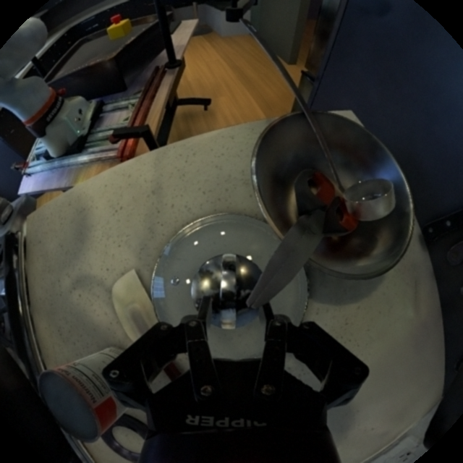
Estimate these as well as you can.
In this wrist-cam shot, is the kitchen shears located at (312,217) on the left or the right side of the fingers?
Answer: Right.
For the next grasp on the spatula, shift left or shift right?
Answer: Left.
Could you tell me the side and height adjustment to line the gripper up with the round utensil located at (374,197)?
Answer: Right 18.4 cm / up 9.7 cm.
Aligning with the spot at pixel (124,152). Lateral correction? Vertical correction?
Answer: Left 26.4 cm / up 20.5 cm.
